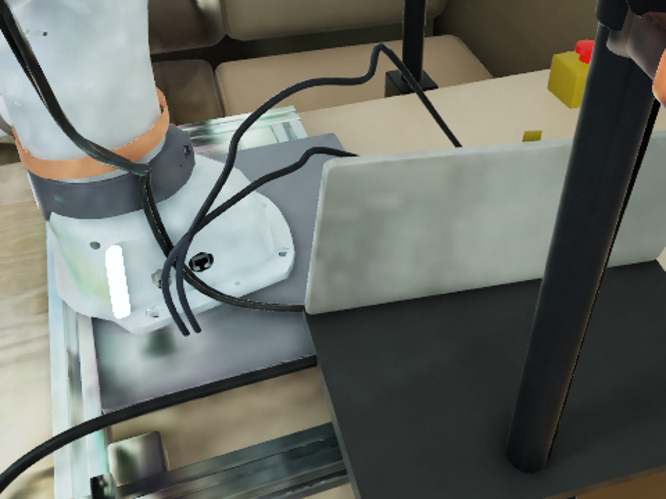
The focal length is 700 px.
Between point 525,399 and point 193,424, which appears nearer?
point 525,399

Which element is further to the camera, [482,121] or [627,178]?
[482,121]

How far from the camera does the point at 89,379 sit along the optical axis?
1.962ft

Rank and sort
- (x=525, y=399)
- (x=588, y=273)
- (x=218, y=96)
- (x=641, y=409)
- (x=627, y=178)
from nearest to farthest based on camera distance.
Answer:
(x=627, y=178)
(x=588, y=273)
(x=525, y=399)
(x=641, y=409)
(x=218, y=96)

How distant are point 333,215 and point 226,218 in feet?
0.50

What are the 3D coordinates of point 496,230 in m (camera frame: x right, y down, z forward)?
(0.135, -0.015, 0.569)

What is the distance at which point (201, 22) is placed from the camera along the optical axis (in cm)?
173.4

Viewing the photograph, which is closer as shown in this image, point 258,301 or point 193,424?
point 193,424

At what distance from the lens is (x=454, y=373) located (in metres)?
0.56

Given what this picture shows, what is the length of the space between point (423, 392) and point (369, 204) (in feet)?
0.52

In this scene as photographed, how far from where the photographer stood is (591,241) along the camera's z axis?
357mm

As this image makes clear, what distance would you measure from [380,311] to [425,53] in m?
1.24

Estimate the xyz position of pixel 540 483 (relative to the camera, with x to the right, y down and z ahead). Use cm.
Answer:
(15.3, 17.3, 50.5)

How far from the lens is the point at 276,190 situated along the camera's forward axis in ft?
2.52

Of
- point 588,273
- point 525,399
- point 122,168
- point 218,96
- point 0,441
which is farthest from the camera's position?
point 218,96

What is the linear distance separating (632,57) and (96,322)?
504 millimetres

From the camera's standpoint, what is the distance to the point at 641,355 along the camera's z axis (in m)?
0.59

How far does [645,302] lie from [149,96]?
1.563ft

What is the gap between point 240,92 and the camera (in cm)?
158.2

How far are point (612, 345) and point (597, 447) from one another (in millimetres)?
105

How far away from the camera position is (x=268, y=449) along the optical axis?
21.26 inches

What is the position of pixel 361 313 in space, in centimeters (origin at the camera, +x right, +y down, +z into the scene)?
(2.4, 5.5, 59.2)

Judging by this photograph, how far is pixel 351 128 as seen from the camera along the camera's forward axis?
37.20 inches
